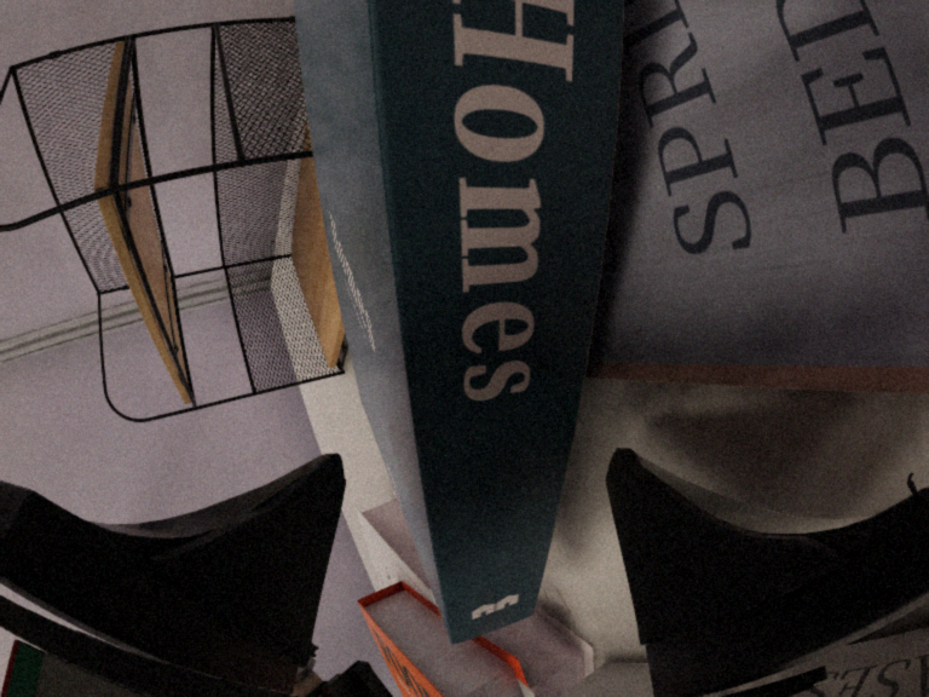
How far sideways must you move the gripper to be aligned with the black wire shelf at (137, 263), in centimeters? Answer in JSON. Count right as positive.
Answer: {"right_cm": -18.4}
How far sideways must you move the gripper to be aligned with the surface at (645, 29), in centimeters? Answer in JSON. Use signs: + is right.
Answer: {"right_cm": 3.1}
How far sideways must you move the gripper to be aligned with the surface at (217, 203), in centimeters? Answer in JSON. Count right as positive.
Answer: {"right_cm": -24.4}
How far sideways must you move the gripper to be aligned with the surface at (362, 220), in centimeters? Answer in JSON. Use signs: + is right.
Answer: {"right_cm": -2.5}
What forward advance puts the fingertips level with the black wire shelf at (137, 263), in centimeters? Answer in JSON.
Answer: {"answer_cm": 10.2}
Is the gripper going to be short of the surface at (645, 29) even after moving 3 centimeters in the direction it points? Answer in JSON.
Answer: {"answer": false}
